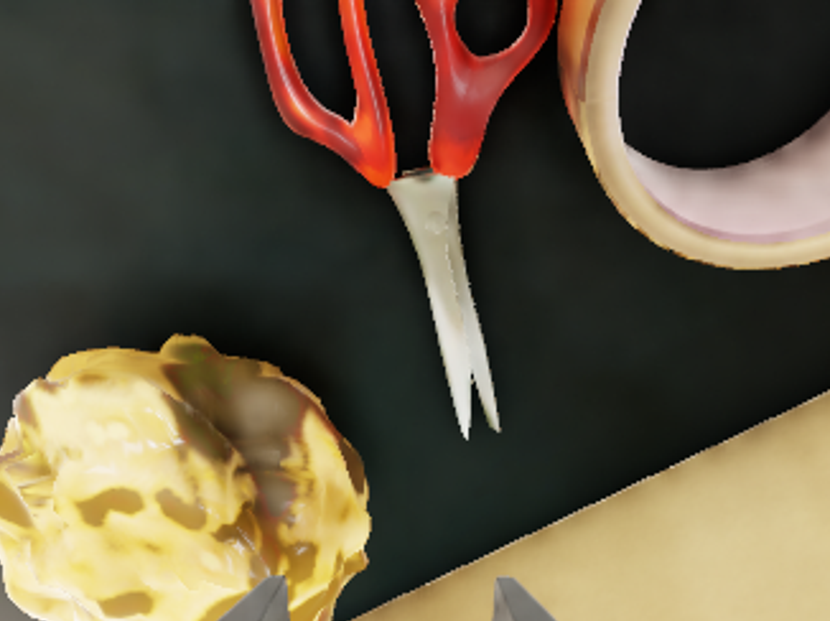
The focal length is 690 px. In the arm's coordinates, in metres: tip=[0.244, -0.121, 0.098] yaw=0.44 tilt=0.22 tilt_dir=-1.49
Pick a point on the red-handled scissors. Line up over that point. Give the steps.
Red-handled scissors: pixel (454, 62)
Going straight down, the gripper lands at: (428, 283)
Error right in the image ≈ 0.005 m
Error up in the image ≈ 0.062 m
Image right, in the arm's axes = (cos(yaw), sin(yaw)) = (cos(0.44), sin(0.44)) = (0.905, 0.426)
Image up, in the arm's axes = (-sin(yaw), cos(yaw)) = (-0.426, 0.905)
Move = error right * image right + error up * image up = 0.005 * (0.905, 0.426) + 0.062 * (-0.426, 0.905) = (-0.022, 0.058) m
Target = tip + move = (0.244, -0.121) + (-0.022, 0.058) = (0.222, -0.063) m
Distance to move = sqrt((-0.022)^2 + 0.058^2) = 0.062 m
Already lined up (within 0.02 m)? 0.062 >= 0.02, so no
